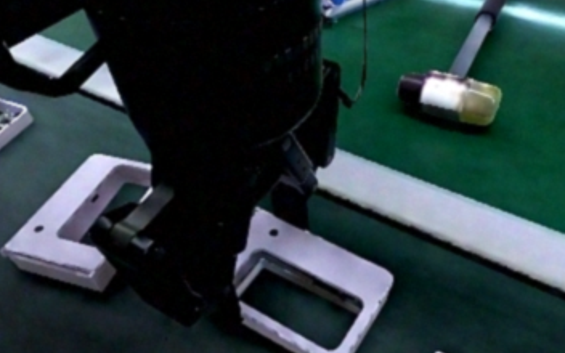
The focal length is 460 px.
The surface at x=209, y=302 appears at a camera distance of 21.2 cm.
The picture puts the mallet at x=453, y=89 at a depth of 34.1 cm.
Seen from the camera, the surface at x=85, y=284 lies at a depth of 27.7 cm.
